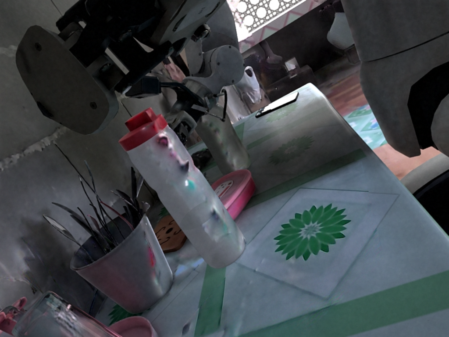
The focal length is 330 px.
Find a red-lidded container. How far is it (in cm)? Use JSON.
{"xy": [193, 206], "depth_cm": 49.5}
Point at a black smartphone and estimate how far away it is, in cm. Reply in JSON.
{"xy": [270, 109], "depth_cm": 116.6}
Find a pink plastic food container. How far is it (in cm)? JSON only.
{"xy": [250, 189], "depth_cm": 69.7}
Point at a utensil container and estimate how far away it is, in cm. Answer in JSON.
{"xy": [134, 281], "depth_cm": 52.0}
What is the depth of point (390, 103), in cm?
56.6
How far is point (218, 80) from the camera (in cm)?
63.8
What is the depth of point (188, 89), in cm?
61.3
